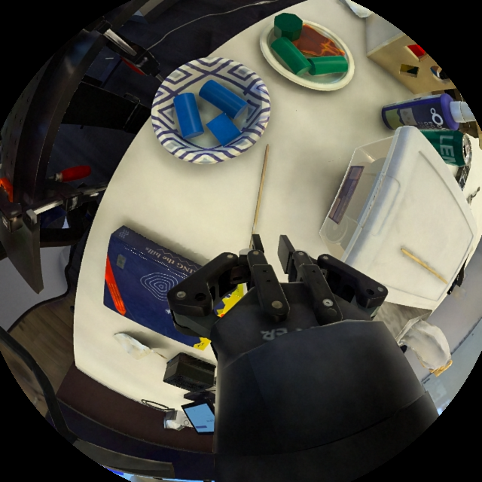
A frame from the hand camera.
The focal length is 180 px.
Q1. lateral offset of the wooden chopstick at pixel 254,230 from the gripper fingers, in centimetres? Use a full sentence.
A1. The TCP must translate sideways to align with the wooden chopstick at pixel 254,230, by 0.5cm left.

Q2. Guess how far the purple spray bottle at pixel 402,117 is from the lens. [centimetres] Use a full sentence.
A2. The distance between the lens and the purple spray bottle at pixel 402,117 is 15.1cm.

Q3. Quick one: fingertip distance to the spot at 382,309, in centimetres? Use a full sentence.
A3. From the end effector fingertips to the spot at 382,309 it is 35.8cm.

Q4. Quick one: lateral offset from the jaws to the purple spray bottle at pixel 402,117, in centimetres? Use a full sentence.
A4. The left/right displacement of the purple spray bottle at pixel 402,117 relative to the tool tip is 21.9cm right.

Q5. How far is it, along the gripper's heading, from the fingertips to the wooden chopstick at pixel 254,230, in centimetres? Use a full sentence.
A5. Counting only the direction the gripper points, the wooden chopstick at pixel 254,230 is ahead of the jaw tips by 9.9cm.

Q6. Along the tool's pointing axis, how far past the tip is the spot at 103,281, in centimetres? Use a full sentence.
A6. The approach-axis offset between the TCP and the spot at 103,281 is 10.4cm.

Q7. Distance the end effector must still advance to draw level with the spot at 186,358, in centimetres? Use a full sentence.
A7. Measured along the approach axis, the fingertips are short of the spot at 186,358 by 8.8cm.

Q8. is the gripper right of the spot at 103,281
A8. Yes

